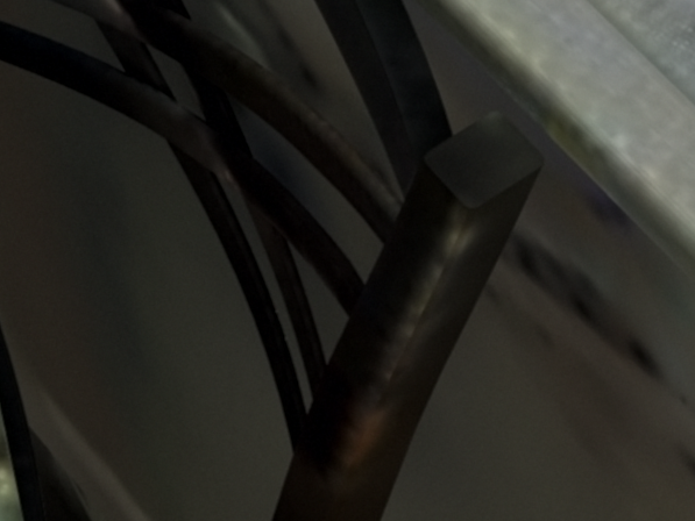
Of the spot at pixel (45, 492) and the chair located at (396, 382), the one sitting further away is the spot at pixel (45, 492).
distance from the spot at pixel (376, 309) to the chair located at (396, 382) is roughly 3 cm
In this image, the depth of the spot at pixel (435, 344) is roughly 93 cm.
